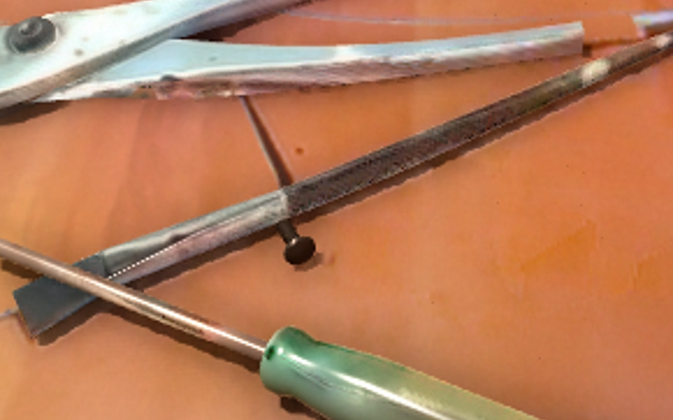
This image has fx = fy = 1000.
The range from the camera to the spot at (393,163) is 0.226m.
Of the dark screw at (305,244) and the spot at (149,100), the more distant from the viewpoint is the spot at (149,100).
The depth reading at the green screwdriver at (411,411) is 0.181m.
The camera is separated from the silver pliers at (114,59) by 0.255m.
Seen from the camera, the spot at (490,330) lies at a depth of 0.205m.
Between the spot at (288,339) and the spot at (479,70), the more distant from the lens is the spot at (479,70).
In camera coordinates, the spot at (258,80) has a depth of 0.247m.
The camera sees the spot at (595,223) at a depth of 0.217m.
